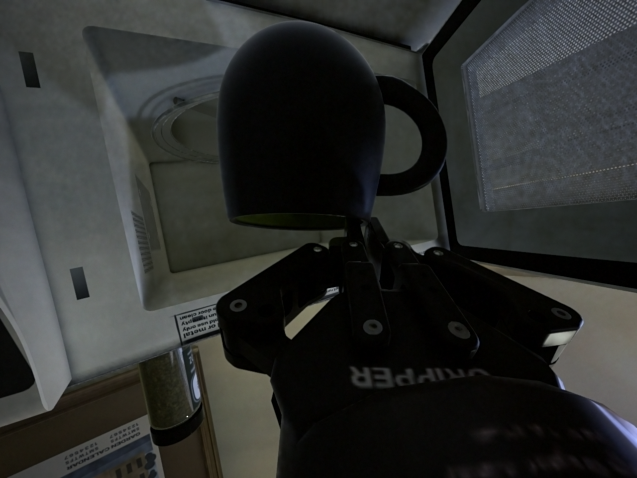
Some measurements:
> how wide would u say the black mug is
132 millimeters
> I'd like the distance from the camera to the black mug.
115 millimeters
